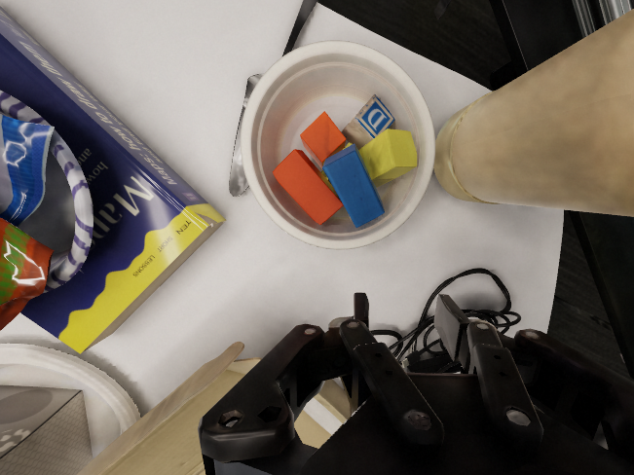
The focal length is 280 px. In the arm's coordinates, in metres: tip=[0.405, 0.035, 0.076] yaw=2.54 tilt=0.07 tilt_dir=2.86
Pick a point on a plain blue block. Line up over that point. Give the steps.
Plain blue block: pixel (366, 206)
Where the gripper would land: (370, 252)
Error right in the picture: about -0.012 m
Error up in the picture: about 0.053 m
Picture right, in the arm's axes = (cos(yaw), sin(yaw)) = (cos(2.54), sin(2.54)) = (-0.824, 0.566)
Picture up, in the arm's axes = (-sin(yaw), cos(yaw)) = (-0.566, -0.824)
Move = error right * picture right + error up * picture up = -0.012 * (-0.824, 0.566) + 0.053 * (-0.566, -0.824) = (-0.020, -0.050) m
Target = tip + move = (0.405, 0.035) + (-0.020, -0.050) = (0.385, -0.015) m
Distance to move = sqrt((-0.020)^2 + (-0.050)^2) = 0.054 m
Lined up before the move (within 0.02 m)? 0.054 >= 0.02, so no
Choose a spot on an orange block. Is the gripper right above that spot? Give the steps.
Orange block: pixel (319, 138)
Where the gripper would land: (370, 252)
Error right in the picture: about -0.053 m
Error up in the picture: about 0.108 m
Picture right, in the arm's axes = (cos(yaw), sin(yaw)) = (cos(2.54), sin(2.54)) = (-0.824, 0.566)
Picture up, in the arm's axes = (-sin(yaw), cos(yaw)) = (-0.566, -0.824)
Move = error right * picture right + error up * picture up = -0.053 * (-0.824, 0.566) + 0.108 * (-0.566, -0.824) = (-0.017, -0.119) m
Target = tip + move = (0.405, 0.035) + (-0.017, -0.119) = (0.388, -0.084) m
Distance to move = sqrt((-0.017)^2 + (-0.119)^2) = 0.120 m
Lined up (within 0.02 m)? 0.120 >= 0.02, so no
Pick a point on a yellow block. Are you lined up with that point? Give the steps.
Yellow block: pixel (383, 158)
Where the gripper would land: (370, 252)
Error right in the picture: about -0.001 m
Error up in the picture: about 0.093 m
Picture right, in the arm's axes = (cos(yaw), sin(yaw)) = (cos(2.54), sin(2.54)) = (-0.824, 0.566)
Picture up, in the arm's axes = (-sin(yaw), cos(yaw)) = (-0.566, -0.824)
Move = error right * picture right + error up * picture up = -0.001 * (-0.824, 0.566) + 0.093 * (-0.566, -0.824) = (-0.052, -0.077) m
Target = tip + move = (0.405, 0.035) + (-0.052, -0.077) = (0.353, -0.042) m
Distance to move = sqrt((-0.052)^2 + (-0.077)^2) = 0.093 m
Lined up (within 0.02 m)? 0.093 >= 0.02, so no
